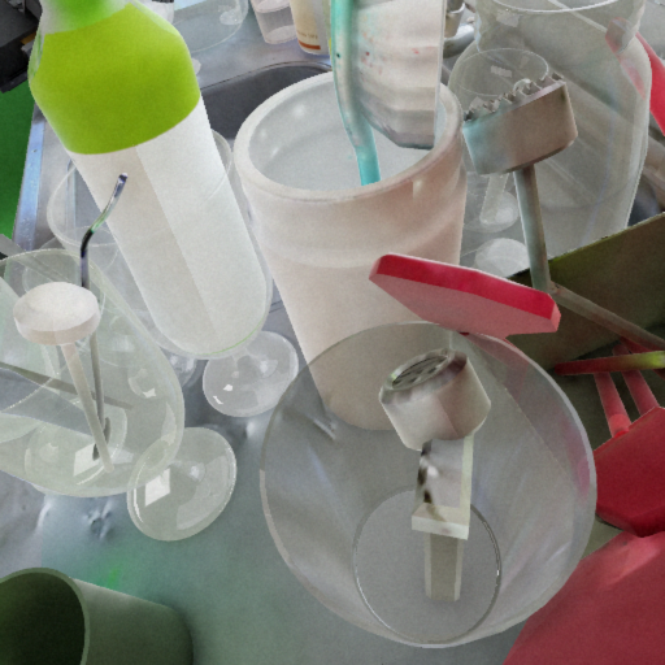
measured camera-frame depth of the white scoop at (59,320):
6.3 inches
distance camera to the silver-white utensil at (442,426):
6.1 inches
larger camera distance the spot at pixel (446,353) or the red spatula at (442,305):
the spot at pixel (446,353)
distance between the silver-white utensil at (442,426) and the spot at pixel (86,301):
5.1 inches
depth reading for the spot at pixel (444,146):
7.1 inches
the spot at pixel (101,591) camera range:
8.9 inches
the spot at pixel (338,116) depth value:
9.6 inches
